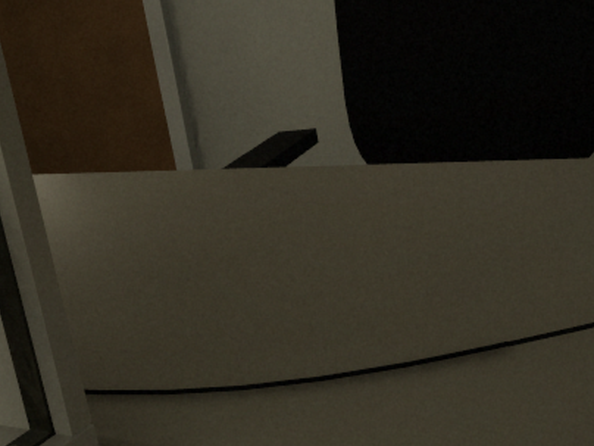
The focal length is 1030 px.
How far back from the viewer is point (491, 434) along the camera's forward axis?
570 mm

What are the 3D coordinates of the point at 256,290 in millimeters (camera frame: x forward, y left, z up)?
(867, 34, -57)

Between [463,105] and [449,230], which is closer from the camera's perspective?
[449,230]

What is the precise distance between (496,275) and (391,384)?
7.58 inches

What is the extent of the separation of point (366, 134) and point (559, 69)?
0.349 metres

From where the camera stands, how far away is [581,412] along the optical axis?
57.7 cm

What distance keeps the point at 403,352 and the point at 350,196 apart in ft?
1.417

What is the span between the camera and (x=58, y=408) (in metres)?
0.612

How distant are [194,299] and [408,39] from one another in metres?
1.010

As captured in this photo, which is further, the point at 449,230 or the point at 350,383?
the point at 449,230

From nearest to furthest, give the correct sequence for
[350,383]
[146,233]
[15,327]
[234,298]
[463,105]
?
[15,327] → [350,383] → [234,298] → [146,233] → [463,105]

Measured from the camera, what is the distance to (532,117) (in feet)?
5.604

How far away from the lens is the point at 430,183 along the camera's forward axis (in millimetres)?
1110

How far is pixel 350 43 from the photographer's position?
5.917 ft

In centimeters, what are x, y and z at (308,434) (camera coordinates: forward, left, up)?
(60.5, -0.7, -12.5)

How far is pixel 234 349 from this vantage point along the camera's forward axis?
75.0cm

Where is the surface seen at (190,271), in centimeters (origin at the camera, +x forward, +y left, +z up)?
(94.9, 9.9, -4.5)

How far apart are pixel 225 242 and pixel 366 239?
15.2 cm

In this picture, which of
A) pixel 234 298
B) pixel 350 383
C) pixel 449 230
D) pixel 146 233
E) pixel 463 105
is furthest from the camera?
pixel 463 105

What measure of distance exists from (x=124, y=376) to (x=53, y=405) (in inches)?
4.95

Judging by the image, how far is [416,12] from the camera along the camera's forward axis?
1.752 metres

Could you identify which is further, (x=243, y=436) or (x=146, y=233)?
(x=146, y=233)

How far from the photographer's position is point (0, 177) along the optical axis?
57.3 centimetres
